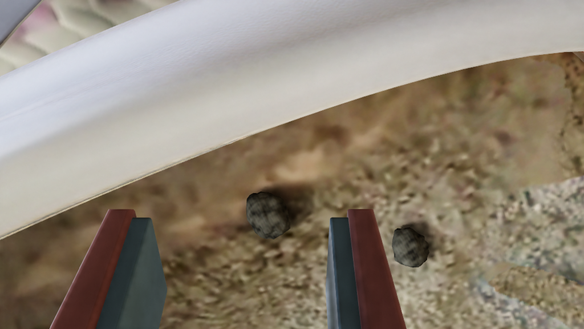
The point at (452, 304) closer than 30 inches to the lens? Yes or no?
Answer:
yes
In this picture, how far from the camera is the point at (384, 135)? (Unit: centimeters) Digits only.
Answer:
27.2
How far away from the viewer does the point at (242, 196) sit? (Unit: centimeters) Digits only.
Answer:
27.3
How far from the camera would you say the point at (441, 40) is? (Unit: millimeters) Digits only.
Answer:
139
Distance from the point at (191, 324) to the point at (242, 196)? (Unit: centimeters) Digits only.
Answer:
7.9
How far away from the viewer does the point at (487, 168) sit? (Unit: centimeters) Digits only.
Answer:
28.0
